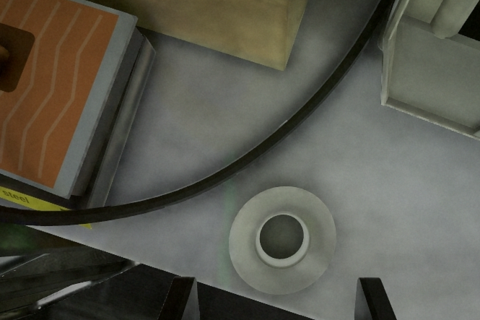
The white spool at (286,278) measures 4.5 cm across.
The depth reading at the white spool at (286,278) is 17.6 cm.
